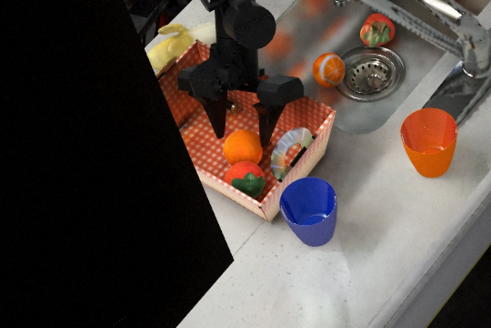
* **the sink drain strainer/the blue cup at <306, 203> closer to camera:** blue cup
* **range the blue cup at <306, 203> to the sink drain strainer at <366, 82> (metres):** 0.43
* **the plush orange at <235, 151> ↔ the orange cup at <422, 138> distance (metres):** 0.27
* **gripper opening for the blue cup at <306, 203> (metres):** 0.08
